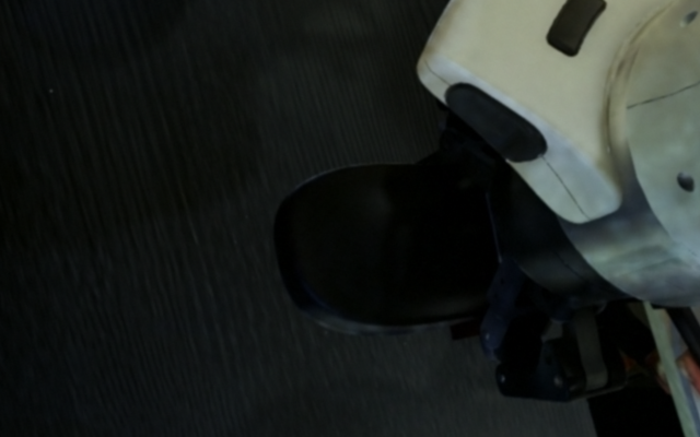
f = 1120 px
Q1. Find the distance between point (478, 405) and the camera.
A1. About 782 mm

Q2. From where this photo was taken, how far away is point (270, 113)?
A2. About 769 mm

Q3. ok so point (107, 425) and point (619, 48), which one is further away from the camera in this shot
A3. Point (107, 425)

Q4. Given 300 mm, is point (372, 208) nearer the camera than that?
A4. No

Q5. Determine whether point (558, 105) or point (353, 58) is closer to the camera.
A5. Point (558, 105)

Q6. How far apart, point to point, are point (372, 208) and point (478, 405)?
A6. About 350 mm

